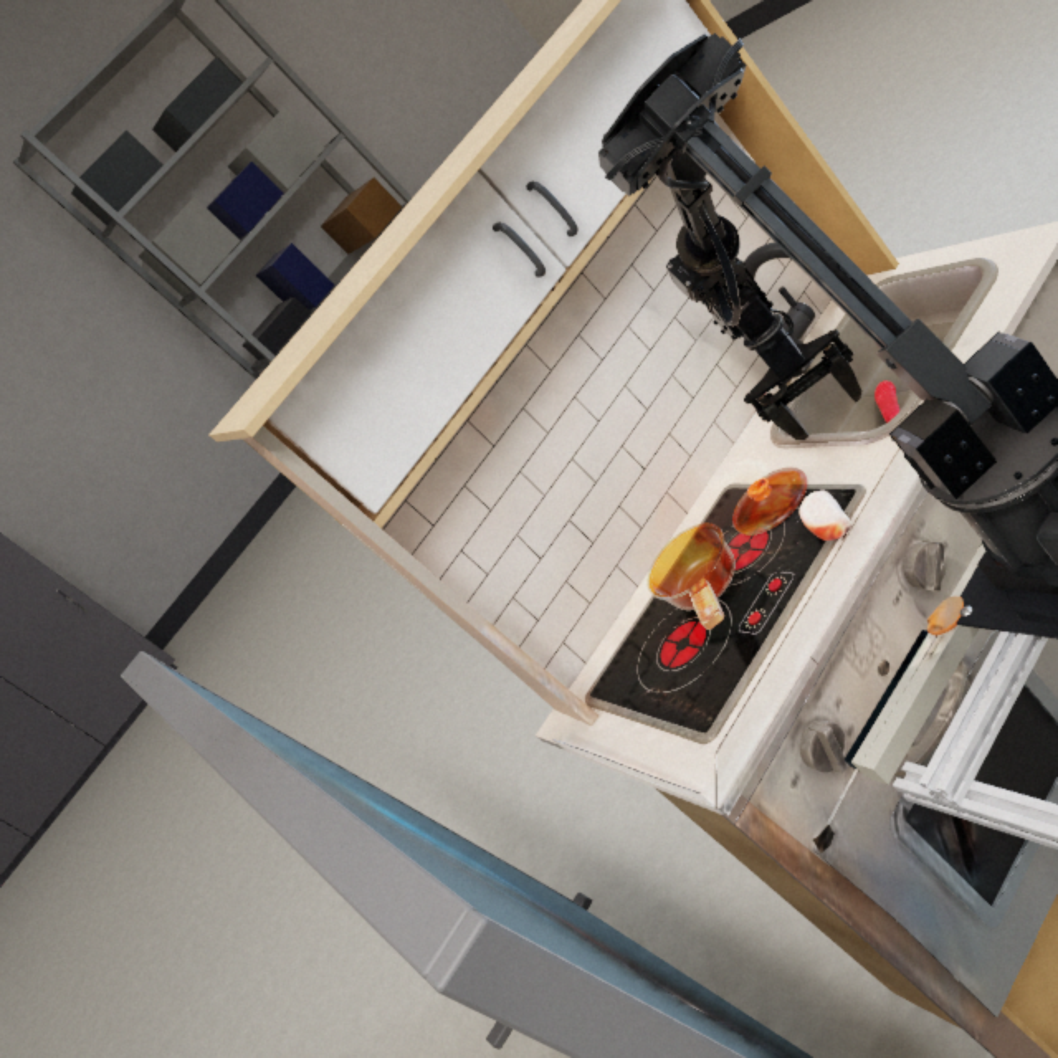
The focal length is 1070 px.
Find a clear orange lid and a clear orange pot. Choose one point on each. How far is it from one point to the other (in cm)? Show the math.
Clear orange lid: pixel (757, 516), depth ≈ 102.9 cm
Clear orange pot: pixel (678, 567), depth ≈ 105.7 cm
Difference across the image ≈ 8.8 cm
Depth difference = 105.7 - 102.9 = 2.8 cm
Total distance = √(difference across the image² + depth difference²) = √(8.8² + 2.8²) = 9.2 cm
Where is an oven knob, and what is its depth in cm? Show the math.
Position in the image: (825, 757)
Opposite edges: (824, 720), (824, 772)
Size in pixels = 772 - 720 = 52 px
Real size ≈ 4.3 cm
Distance from the camera = focal length × real size / size in pixels = 1070 × 4.3 / 52 = 88.5 cm
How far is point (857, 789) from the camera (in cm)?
90.9
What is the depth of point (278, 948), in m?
2.447
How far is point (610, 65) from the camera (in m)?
1.008
